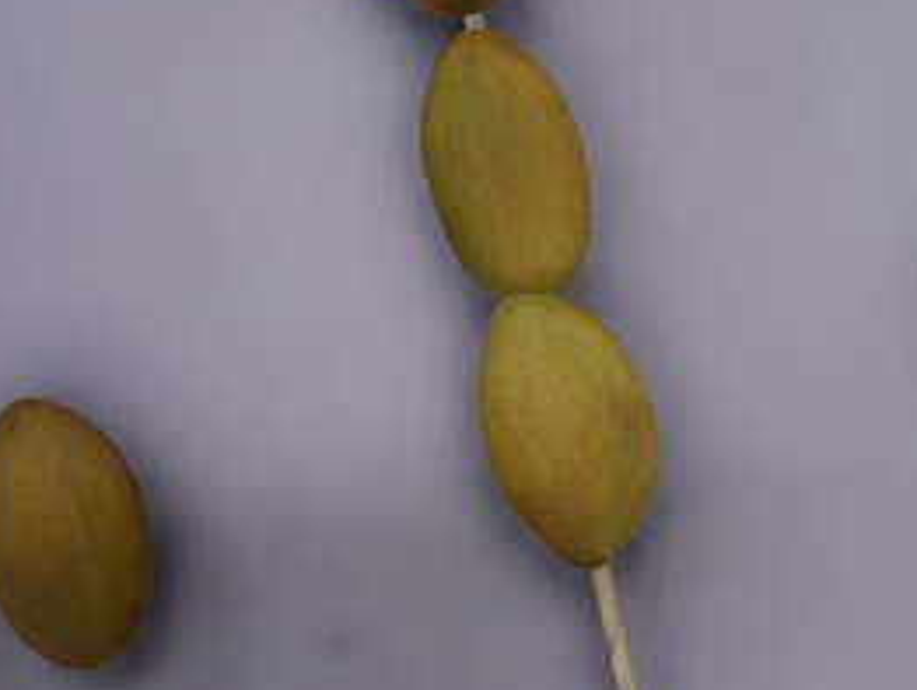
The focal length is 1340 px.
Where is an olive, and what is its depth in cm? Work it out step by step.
Pixel: (33, 499)
Edges: (61, 402), (61, 665)
Size in pixels = 665 - 402 = 263 px
Physical size ≈ 3.6 cm
Depth = focal length * physical size / size in pixels = 1340 * 3.6 / 263 = 18.3 cm
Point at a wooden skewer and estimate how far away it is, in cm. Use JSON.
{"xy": [614, 639], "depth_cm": 18.9}
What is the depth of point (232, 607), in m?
0.199
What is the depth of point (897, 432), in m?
0.195
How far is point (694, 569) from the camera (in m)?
0.198
